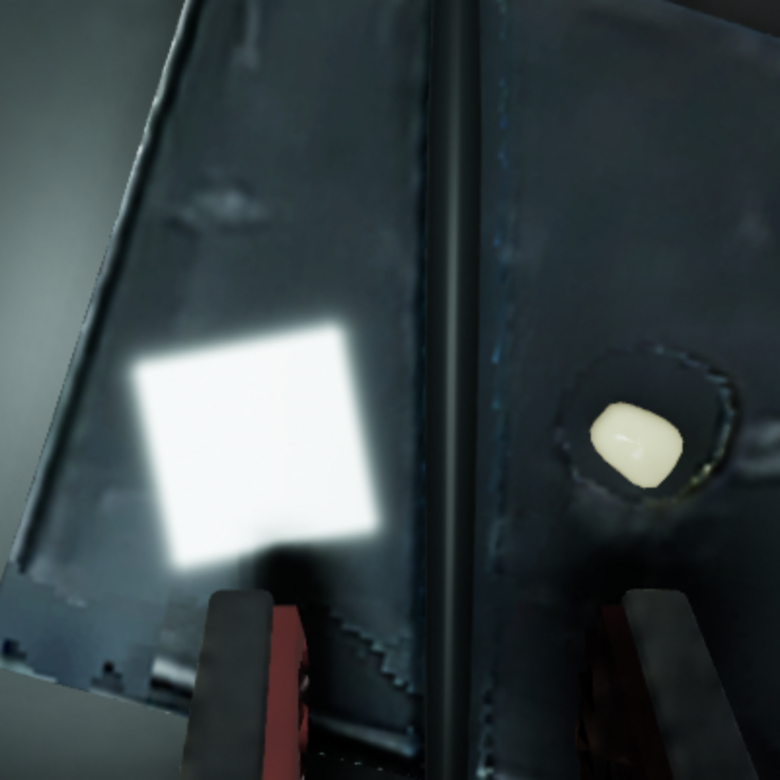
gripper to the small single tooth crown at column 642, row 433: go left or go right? right
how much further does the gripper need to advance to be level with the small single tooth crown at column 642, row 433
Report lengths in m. 0.020 m
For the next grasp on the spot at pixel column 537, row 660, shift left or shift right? right
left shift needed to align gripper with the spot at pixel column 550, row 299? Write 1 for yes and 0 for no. 0
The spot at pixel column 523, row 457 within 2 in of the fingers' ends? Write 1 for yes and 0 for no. 1
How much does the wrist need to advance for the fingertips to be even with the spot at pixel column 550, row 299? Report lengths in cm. 3.1 cm
